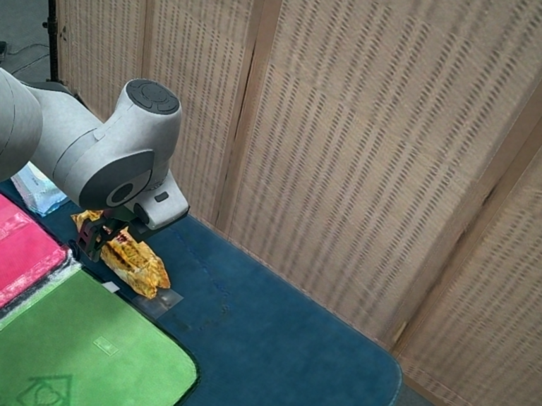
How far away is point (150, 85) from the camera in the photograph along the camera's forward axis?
0.81m

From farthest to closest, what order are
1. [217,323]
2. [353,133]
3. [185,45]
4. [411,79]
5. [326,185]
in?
[185,45], [326,185], [353,133], [411,79], [217,323]

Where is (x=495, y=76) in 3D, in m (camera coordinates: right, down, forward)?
(0.410, -0.231, 1.184)

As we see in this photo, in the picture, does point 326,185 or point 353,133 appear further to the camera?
point 326,185

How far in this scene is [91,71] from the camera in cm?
216.0

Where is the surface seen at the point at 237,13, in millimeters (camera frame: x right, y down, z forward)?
(-71, -402, 1375)

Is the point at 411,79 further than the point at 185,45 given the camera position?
No

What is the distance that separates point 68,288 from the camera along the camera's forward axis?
3.328 feet

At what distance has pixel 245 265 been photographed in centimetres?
112.1

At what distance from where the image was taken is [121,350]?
0.96 metres

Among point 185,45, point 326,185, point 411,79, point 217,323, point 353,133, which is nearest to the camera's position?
point 217,323

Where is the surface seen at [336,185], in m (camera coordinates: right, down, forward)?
(0.150, -0.041, 1.495)

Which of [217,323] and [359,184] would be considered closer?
[217,323]

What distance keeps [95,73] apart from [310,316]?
1392 mm

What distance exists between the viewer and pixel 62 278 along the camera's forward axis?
40.30 inches

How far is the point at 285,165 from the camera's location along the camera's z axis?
1520 mm

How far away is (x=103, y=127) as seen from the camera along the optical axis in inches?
30.38

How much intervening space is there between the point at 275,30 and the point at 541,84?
1.689 ft

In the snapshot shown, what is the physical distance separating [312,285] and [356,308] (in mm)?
131

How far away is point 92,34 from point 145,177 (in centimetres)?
140.3

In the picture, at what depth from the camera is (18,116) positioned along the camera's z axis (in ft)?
1.78

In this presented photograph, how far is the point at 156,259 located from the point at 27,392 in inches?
10.70

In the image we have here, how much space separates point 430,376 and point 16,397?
1.19 meters
